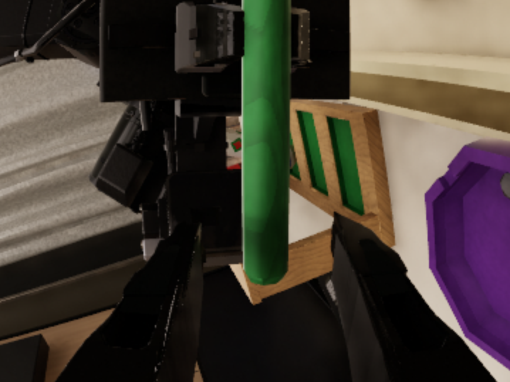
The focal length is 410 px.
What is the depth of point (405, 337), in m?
0.075
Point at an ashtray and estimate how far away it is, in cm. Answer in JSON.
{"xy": [473, 274], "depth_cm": 25.6}
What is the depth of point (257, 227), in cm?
10.8
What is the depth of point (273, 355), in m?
0.536
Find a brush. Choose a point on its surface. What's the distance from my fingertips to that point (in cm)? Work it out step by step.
Where the fingertips would meet: pixel (268, 220), depth ~ 11.1 cm
Brush: pixel (257, 129), depth ~ 10.4 cm
Ahead = object depth - fingertip depth = 10.4 - 11.1 = -0.7 cm
Right of the fingertips ~ -0.3 cm
Down from the fingertips ~ -2.4 cm
Distance = sqrt(ahead**2 + right**2 + down**2) = sqrt((-0.7)**2 + (-0.3)**2 + (-2.4)**2) = 2.5 cm
